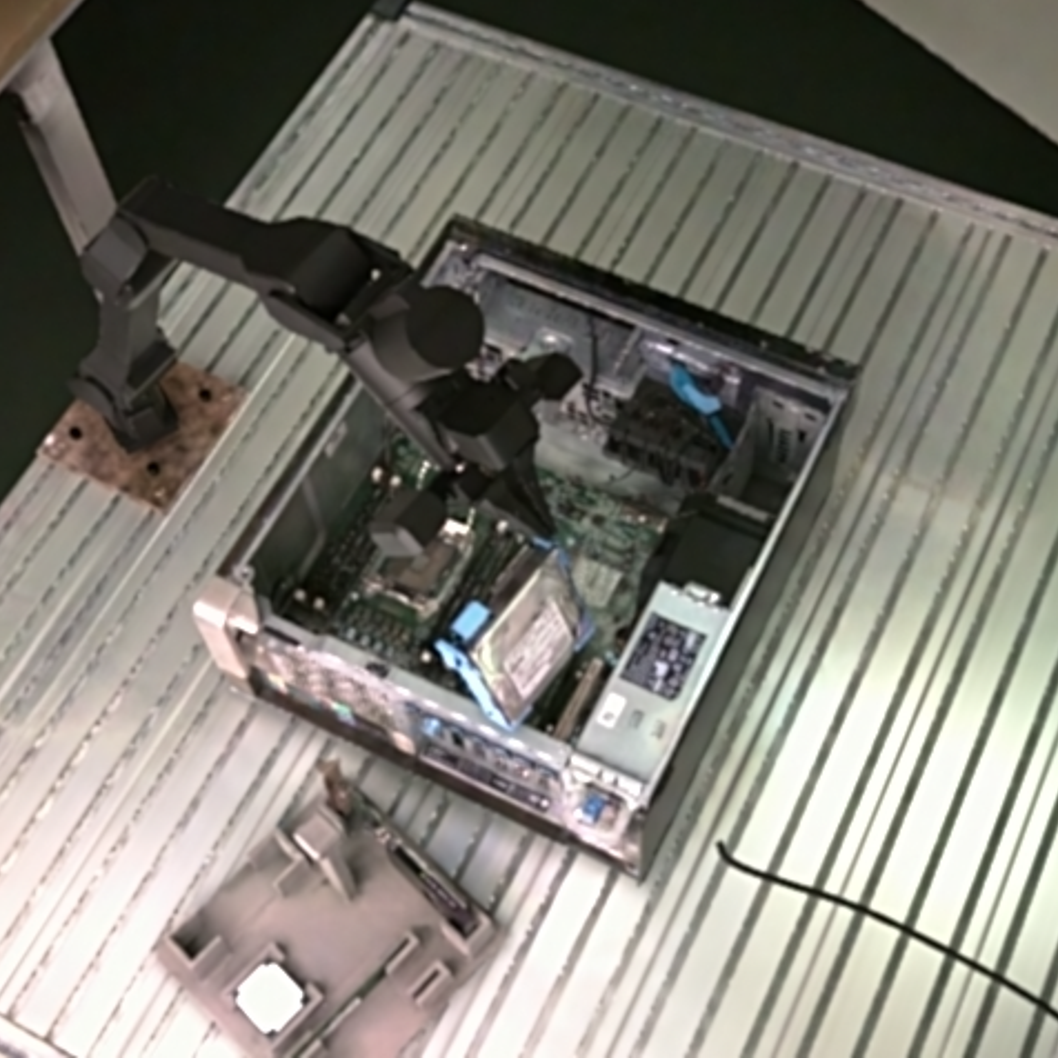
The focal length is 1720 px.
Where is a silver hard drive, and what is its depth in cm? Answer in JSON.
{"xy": [518, 647], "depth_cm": 127.8}
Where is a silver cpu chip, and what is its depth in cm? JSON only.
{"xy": [272, 1012], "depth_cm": 140.0}
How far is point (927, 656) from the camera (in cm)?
155.9
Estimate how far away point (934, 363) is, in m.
1.724
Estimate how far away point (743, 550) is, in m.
1.436
